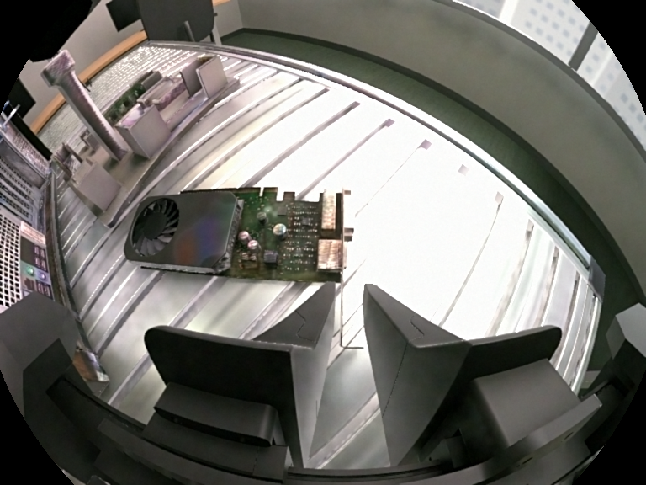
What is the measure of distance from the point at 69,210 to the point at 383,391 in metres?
0.355

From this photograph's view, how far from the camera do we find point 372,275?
0.463ft

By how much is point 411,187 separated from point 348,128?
0.253 ft

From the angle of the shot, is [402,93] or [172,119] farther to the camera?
[402,93]

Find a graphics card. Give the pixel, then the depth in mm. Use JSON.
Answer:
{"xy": [245, 230], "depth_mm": 151}

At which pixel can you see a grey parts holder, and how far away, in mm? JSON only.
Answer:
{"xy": [161, 108], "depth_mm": 212}

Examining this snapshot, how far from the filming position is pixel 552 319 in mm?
121

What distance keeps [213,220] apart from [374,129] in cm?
15.3

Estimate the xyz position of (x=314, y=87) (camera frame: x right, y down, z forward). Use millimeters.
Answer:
(-9, -166, 220)

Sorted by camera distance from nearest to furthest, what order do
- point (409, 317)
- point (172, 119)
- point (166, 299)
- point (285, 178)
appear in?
1. point (409, 317)
2. point (166, 299)
3. point (285, 178)
4. point (172, 119)

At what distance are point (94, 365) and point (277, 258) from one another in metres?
0.170

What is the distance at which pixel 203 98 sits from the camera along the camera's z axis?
0.213m

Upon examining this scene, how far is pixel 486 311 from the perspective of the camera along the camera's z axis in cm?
12.9

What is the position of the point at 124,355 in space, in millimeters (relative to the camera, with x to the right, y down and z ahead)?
(-145, 82, 117)

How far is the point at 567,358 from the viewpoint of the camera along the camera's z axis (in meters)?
0.106

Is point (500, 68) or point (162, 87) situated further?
point (500, 68)

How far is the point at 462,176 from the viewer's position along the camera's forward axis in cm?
18.7

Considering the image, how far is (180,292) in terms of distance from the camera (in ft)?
0.450

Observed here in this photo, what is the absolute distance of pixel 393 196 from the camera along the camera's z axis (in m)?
0.163
